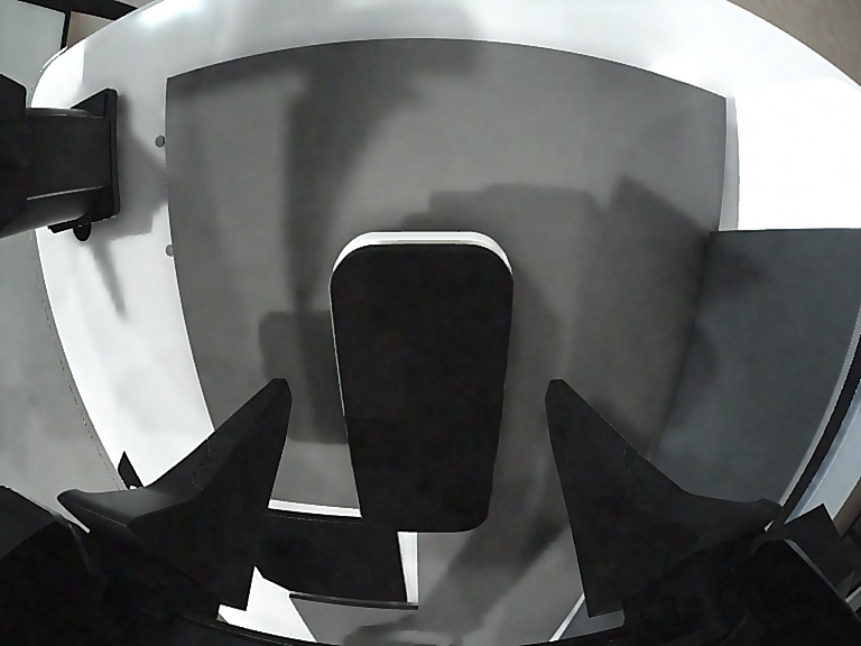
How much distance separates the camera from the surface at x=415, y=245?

11.3 cm.

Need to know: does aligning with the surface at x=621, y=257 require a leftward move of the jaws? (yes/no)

No.

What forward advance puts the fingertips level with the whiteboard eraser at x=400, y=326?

0.8 cm.

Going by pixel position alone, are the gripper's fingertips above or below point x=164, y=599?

Above.

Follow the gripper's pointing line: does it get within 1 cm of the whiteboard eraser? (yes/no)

No.

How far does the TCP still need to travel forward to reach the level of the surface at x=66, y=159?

2.8 cm.

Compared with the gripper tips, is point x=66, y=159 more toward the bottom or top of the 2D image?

Top.

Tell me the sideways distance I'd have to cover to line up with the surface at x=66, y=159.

Left by 14.5 cm.

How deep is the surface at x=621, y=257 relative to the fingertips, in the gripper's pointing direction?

4.3 cm.

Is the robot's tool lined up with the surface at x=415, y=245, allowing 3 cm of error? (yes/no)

No.

